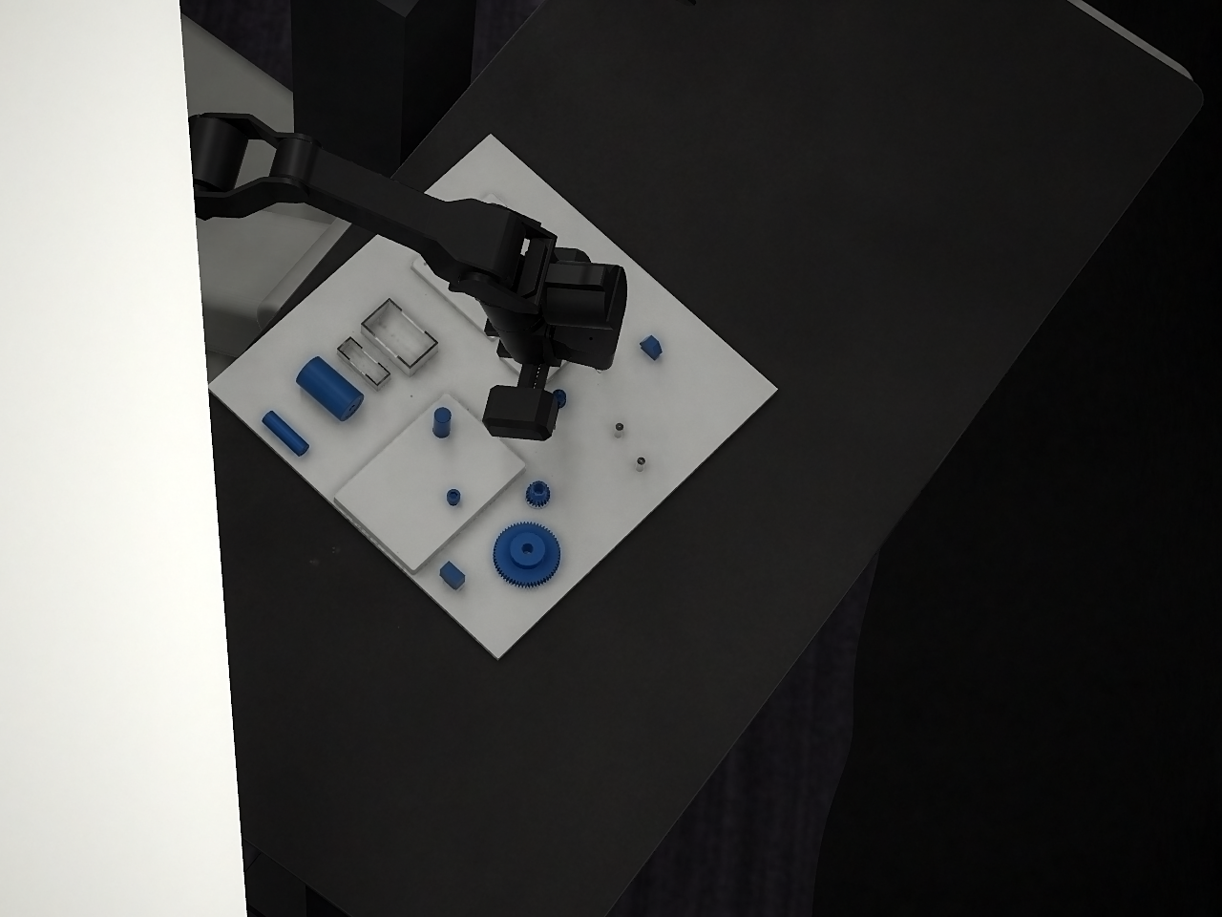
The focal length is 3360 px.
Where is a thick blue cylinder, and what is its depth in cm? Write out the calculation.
Position in the image: (316, 376)
Edge pixels: (304, 366), (355, 411)
Apparent size = √((355 − 304)² + (411 − 366)²) = 68 px
Actual size ≈ 6.5 cm
Distance from the camera = focal length × actual size ÷ apparent size = 3360 × 6.5 ÷ 68 = 321.2 cm
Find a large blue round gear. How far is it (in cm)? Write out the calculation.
Position in the image: (524, 565)
Edge pixels: (492, 554), (560, 554)
Apparent size = 560 − 492 = 68 px
Actual size ≈ 6.3 cm
Distance from the camera = focal length × actual size ÷ apparent size = 3360 × 6.3 ÷ 68 = 311.3 cm
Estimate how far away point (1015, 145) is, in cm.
334.0
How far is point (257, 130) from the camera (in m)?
2.878
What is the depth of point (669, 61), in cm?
334.7
